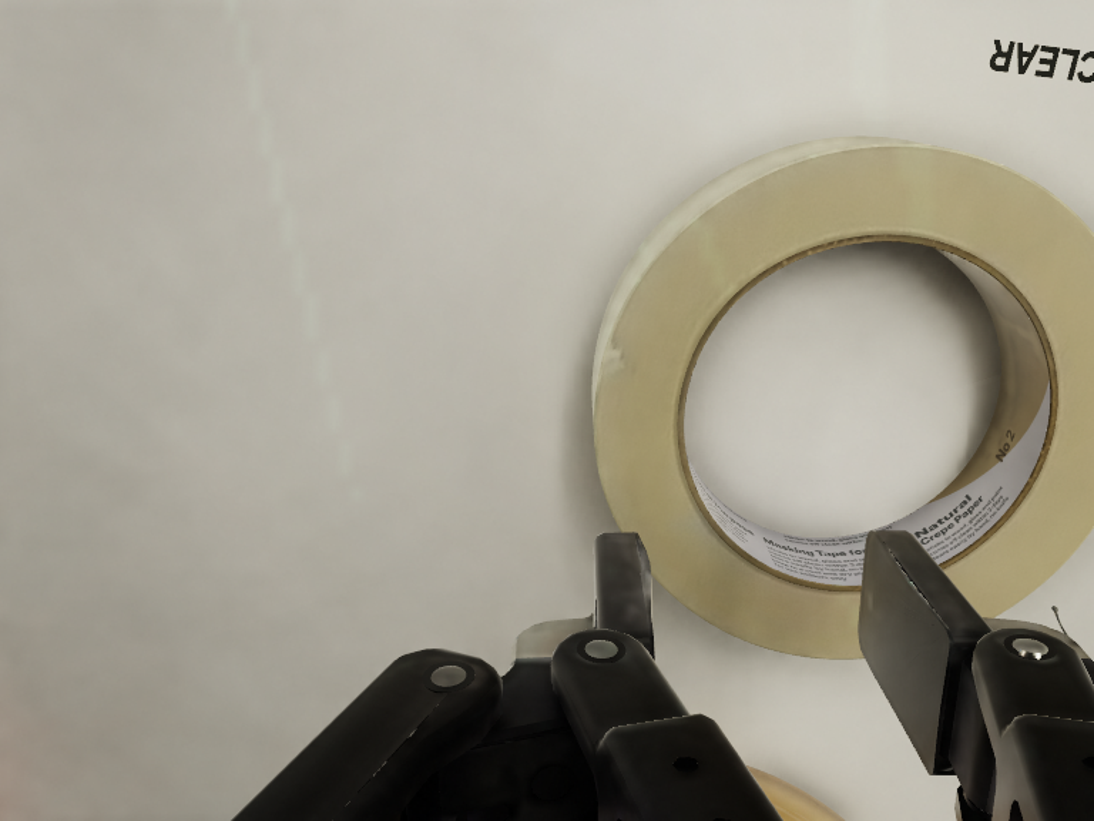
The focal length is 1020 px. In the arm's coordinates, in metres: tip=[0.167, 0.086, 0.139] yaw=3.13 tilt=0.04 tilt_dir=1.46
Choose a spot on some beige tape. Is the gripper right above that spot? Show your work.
Beige tape: pixel (707, 553)
Going straight down, the gripper lands at: (690, 428)
Offset right in the picture ~ 0.001 m
Offset up in the picture ~ -0.021 m
Picture right, in the arm's axes = (cos(yaw), sin(yaw)) = (cos(3.13), sin(3.13)) = (-1.000, 0.012)
Picture up, in the arm's axes = (-sin(yaw), cos(yaw)) = (-0.012, -1.000)
Move = offset right * picture right + offset up * picture up = 0.001 * (-1.000, 0.012) + (-0.021) * (-0.012, -1.000) = (-0.001, 0.021) m
New position = tip + move = (0.167, 0.086) + (-0.001, 0.021) = (0.166, 0.107) m
Length of the move = sqrt((-0.001)**2 + 0.021**2) = 0.021 m
Lined up (within 0.02 m)? 0.021 >= 0.02, so no
